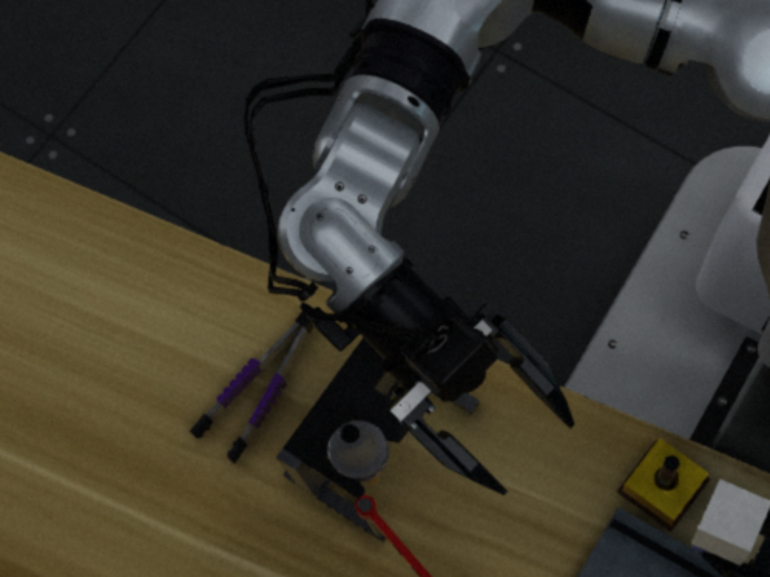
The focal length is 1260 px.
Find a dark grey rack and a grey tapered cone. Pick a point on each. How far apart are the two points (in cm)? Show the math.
Dark grey rack: pixel (372, 394), depth ~ 94.7 cm
Grey tapered cone: pixel (366, 451), depth ~ 90.9 cm
Gap in the image plane ~ 4.2 cm
Depth gap = 94.7 - 90.9 = 3.8 cm
Total distance = sqrt(gap in the image plane**2 + depth gap**2) = sqrt(4.2**2 + 3.8**2) = 5.7 cm
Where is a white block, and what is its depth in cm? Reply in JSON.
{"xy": [733, 517], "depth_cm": 69.3}
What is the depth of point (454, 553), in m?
1.013
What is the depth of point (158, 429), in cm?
105.0
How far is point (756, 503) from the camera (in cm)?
69.4
